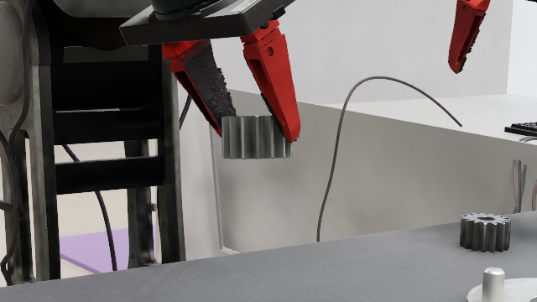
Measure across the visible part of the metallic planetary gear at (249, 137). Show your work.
True size ≈ 3.8 cm
Endpoints: (221, 137), (284, 137)
Size in the image = 284 - 221 = 63 px
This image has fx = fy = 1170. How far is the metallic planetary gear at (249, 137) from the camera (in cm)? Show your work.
Depth = focal length · true size / size in the image = 1170 · 3.8 / 63 = 70.6 cm
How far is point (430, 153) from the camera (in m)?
2.29
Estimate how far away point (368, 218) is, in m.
2.49
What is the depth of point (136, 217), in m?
1.29
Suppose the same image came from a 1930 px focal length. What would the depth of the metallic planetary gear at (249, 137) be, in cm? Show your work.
Depth = focal length · true size / size in the image = 1930 · 3.8 / 63 = 116.4 cm
